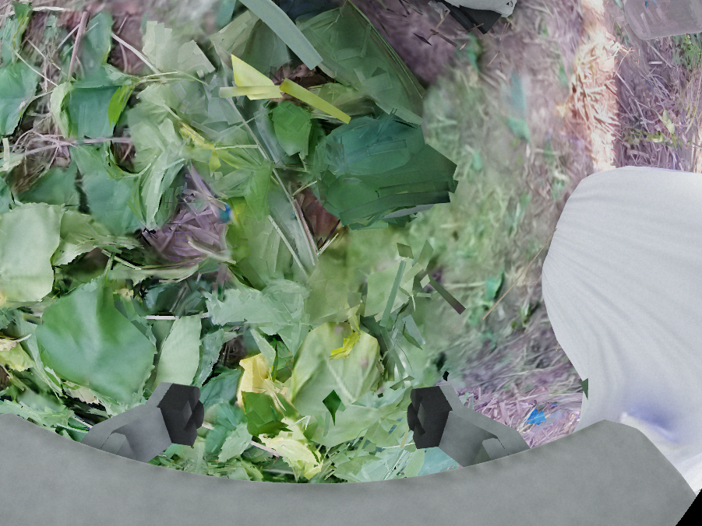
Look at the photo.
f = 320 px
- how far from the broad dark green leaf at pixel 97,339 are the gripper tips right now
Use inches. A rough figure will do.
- roughly 12in
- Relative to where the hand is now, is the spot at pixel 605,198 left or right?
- right
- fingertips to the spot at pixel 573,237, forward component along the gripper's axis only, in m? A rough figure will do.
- roughly 0.24m
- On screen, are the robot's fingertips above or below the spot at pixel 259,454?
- above
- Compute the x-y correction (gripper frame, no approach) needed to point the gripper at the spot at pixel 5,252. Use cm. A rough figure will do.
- left: 35cm, up: 2cm
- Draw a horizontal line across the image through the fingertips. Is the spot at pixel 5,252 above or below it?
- above
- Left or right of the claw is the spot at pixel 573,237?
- right
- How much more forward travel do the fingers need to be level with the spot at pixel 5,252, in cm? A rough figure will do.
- roughly 14cm
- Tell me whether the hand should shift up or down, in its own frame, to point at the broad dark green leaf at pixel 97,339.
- down
